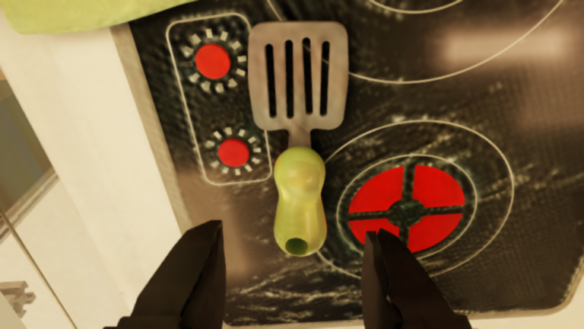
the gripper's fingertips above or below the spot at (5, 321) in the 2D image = Above
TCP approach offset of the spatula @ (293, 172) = 23 millimeters
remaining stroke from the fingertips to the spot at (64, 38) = 47 millimeters
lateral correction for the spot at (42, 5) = Left
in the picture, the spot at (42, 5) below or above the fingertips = Above
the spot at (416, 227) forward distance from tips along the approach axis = 41 millimeters
